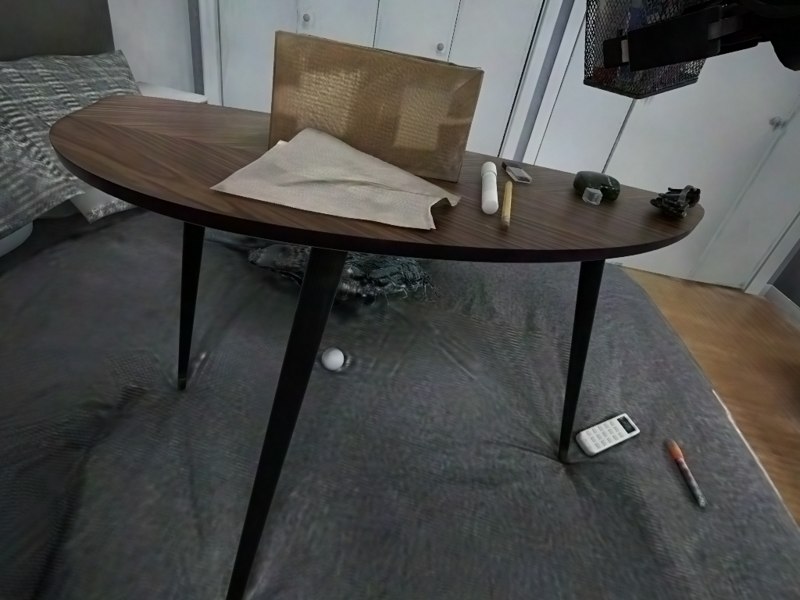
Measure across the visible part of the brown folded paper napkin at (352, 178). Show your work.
Actual size ≈ 17.6 cm
Endpoints: (259, 158), (457, 202)
Size in the image = √((457 - 259)² + (202 - 158)²) = 203 px
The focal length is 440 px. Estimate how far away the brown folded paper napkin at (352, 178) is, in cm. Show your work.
Distance from the camera = focal length · actual size / size in the image = 440 · 17.6 / 203 = 38.1 cm
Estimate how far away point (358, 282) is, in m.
1.045
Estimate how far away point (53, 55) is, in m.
1.153
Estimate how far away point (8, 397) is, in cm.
68.4
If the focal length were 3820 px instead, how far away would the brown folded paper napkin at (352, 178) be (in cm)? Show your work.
Distance from the camera = focal length · actual size / size in the image = 3820 · 17.6 / 203 = 331.2 cm
